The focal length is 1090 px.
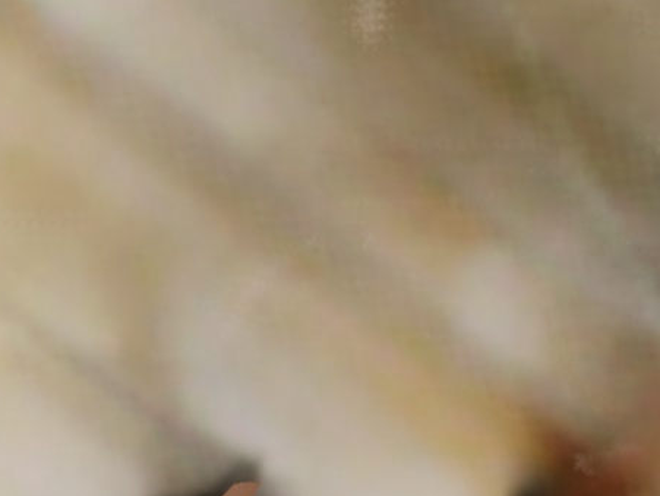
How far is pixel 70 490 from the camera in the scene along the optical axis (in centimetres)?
17.1

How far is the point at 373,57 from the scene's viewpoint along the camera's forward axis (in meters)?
0.169

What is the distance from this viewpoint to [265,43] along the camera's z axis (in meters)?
0.169

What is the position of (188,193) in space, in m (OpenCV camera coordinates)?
(-0.022, -0.008, 0.170)

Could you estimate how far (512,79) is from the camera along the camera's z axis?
0.556 feet

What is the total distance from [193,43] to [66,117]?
2.3 cm

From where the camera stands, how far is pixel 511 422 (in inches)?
6.71

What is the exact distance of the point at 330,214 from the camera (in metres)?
0.170

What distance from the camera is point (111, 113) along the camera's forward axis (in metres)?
0.170

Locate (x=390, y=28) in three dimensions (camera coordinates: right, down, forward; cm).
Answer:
(0.9, -3.4, 16.9)

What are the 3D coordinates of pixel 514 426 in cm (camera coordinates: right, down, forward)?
(2.9, 2.8, 17.0)

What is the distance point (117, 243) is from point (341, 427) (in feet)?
0.149

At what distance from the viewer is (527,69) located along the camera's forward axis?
169mm

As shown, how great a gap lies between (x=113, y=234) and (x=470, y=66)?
0.061 meters

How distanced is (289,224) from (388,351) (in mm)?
25

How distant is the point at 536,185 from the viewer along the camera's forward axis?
6.68 inches

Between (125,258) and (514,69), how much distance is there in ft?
0.221
